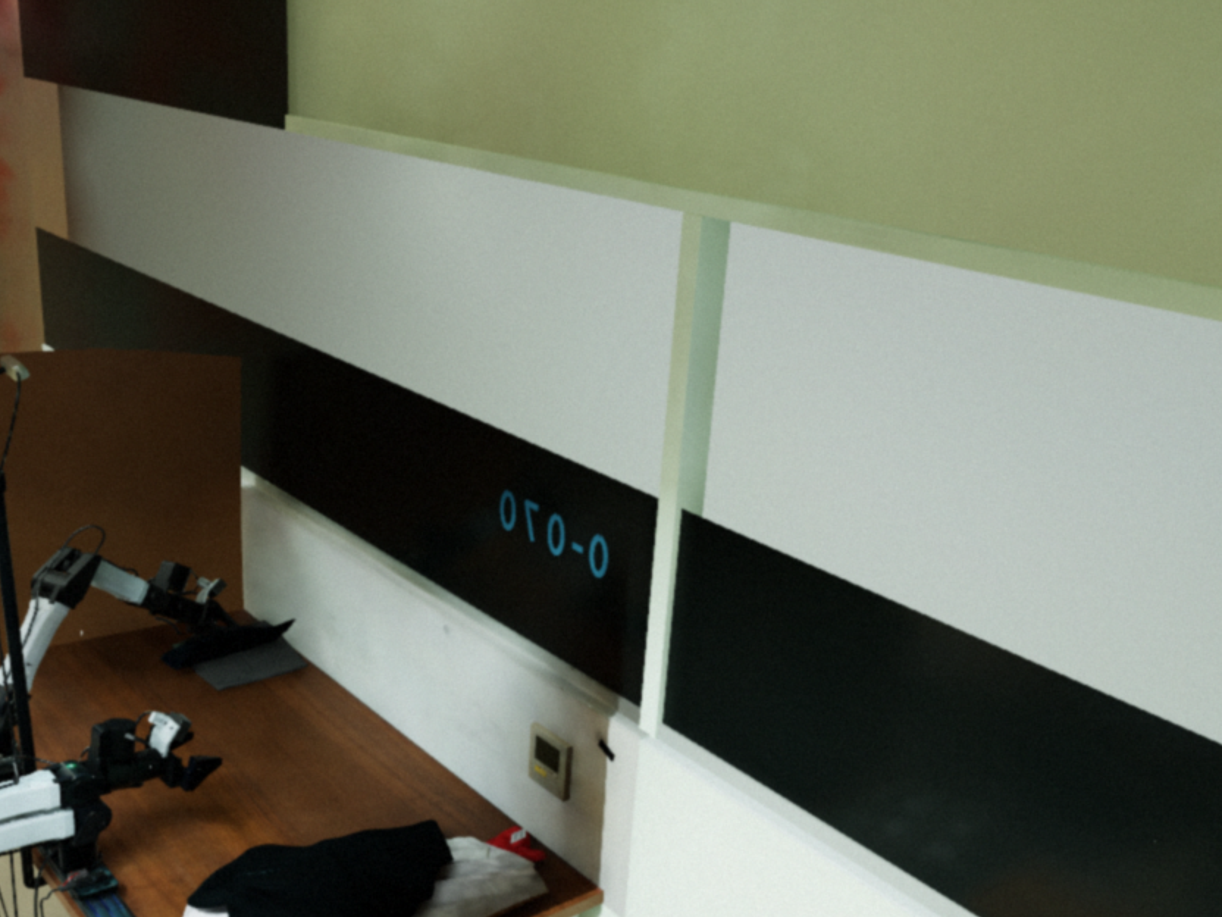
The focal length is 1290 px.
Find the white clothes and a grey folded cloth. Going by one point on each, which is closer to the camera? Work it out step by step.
White clothes: at (466, 882), depth ≈ 242.6 cm
Grey folded cloth: at (226, 669), depth ≈ 321.2 cm
Depths: 242.6 < 321.2
Closer: white clothes
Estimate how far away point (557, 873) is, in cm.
255.2
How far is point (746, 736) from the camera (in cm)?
218.8
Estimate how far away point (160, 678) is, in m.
3.16
